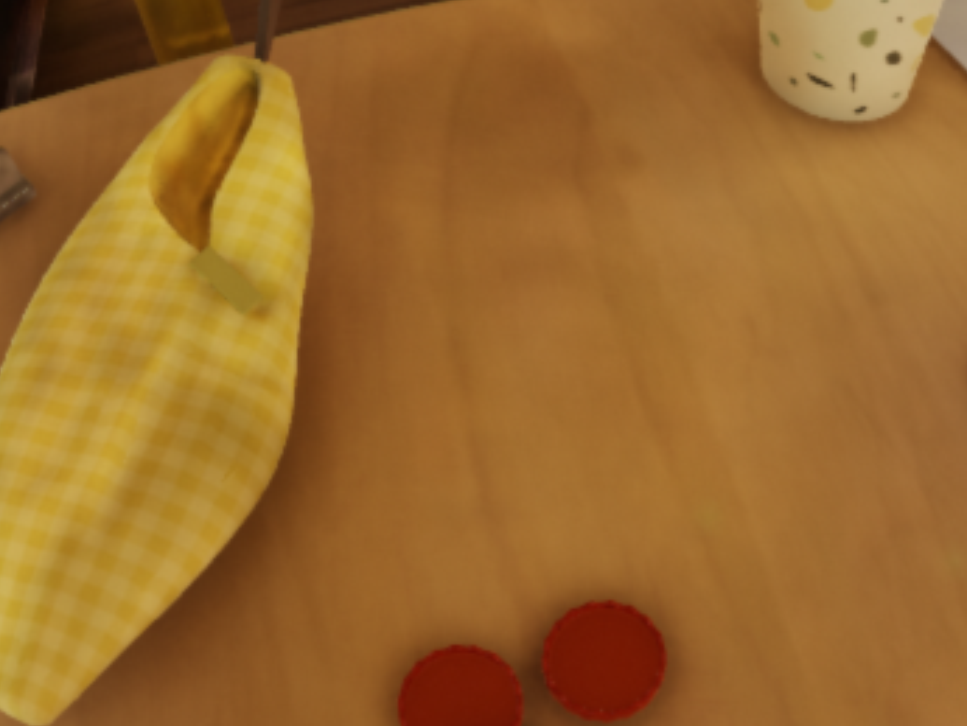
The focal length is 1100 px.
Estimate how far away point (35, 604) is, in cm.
25.5
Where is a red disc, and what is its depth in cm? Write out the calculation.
Location: (620, 646)
Opposite edges: (560, 704), (648, 617)
Span in the image = sqrt((648 - 560)**2 + (704 - 617)**2) = 124 px
True span ~ 3.2 cm
Depth = focal length * true span / span in the image = 1100 * 3.2 / 124 = 28.4 cm
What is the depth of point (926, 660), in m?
0.267
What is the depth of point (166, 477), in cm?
27.2
